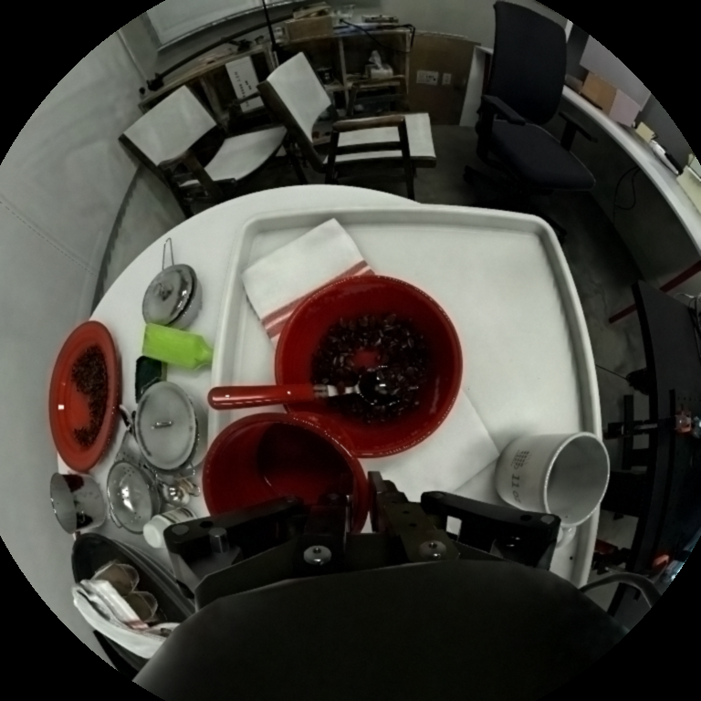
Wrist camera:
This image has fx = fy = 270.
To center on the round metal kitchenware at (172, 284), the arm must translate left.
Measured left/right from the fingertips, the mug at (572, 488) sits 21 cm right.
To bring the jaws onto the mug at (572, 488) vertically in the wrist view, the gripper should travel 5 cm down.
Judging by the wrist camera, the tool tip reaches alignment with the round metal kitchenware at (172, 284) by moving up.
